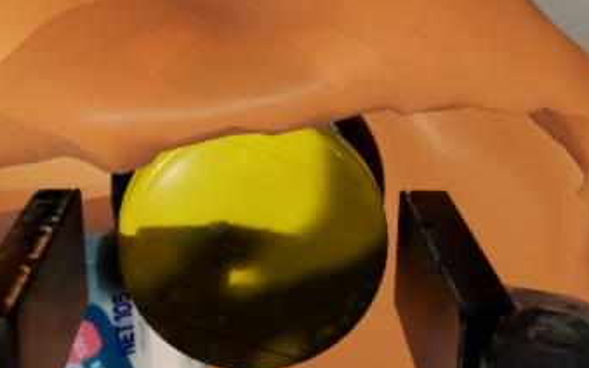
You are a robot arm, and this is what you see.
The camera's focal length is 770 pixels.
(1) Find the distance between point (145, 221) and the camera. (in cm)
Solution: About 11.0 centimetres.
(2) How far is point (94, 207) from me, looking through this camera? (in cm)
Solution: About 19.4 centimetres.
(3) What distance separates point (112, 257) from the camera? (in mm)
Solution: About 174 millimetres.
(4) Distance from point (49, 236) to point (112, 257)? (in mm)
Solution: About 71 millimetres.
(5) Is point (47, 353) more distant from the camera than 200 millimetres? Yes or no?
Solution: No.
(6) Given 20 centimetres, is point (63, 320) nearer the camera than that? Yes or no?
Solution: Yes.
